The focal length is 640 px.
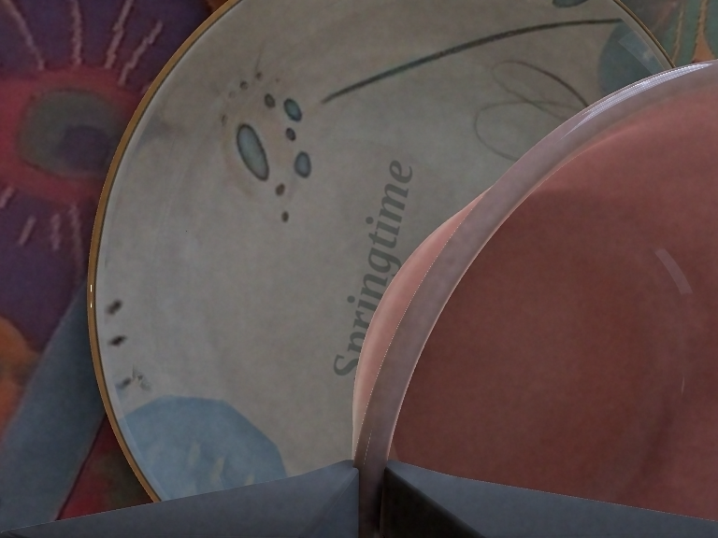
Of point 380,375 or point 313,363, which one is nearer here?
point 380,375

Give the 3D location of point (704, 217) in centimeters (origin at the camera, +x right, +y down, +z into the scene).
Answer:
(8.4, -1.3, 15.5)

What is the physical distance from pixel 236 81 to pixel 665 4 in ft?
0.54

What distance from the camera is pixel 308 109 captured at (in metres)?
0.19

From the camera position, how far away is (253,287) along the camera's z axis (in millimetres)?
195

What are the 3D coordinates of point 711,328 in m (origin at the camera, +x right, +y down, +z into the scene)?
(0.096, 0.016, 0.175)

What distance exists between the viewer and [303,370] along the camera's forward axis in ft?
0.67

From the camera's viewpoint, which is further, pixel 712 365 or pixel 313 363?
pixel 313 363

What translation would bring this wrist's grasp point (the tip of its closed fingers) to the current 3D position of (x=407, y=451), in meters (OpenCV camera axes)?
(0.010, 0.008, 0.055)

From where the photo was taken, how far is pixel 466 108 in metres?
0.21

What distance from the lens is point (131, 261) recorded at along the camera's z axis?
16.9cm

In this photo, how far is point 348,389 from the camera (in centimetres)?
21.0

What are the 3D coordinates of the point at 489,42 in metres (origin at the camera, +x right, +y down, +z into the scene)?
(0.041, -0.072, 0.204)

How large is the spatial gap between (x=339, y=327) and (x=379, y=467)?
0.12 m

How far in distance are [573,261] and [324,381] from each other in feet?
0.28

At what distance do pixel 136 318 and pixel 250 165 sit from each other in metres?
0.06

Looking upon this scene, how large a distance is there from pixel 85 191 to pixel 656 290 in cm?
16.4

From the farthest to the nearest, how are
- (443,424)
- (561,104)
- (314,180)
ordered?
(561,104) → (314,180) → (443,424)

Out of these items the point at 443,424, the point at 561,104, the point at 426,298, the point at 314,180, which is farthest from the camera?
the point at 561,104

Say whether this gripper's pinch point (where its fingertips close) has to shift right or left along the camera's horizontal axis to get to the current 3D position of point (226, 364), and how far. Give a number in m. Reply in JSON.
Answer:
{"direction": "left", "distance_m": 0.042}

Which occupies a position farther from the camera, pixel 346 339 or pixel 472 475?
pixel 346 339

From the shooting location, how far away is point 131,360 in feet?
0.56

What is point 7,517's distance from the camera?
0.592 feet

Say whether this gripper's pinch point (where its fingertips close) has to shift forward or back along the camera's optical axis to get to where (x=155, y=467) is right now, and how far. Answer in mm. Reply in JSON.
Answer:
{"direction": "forward", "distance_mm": 62}

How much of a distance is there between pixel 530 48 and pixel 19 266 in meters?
0.17

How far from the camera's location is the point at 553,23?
201 mm

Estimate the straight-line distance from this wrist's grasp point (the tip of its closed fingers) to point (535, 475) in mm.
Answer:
86
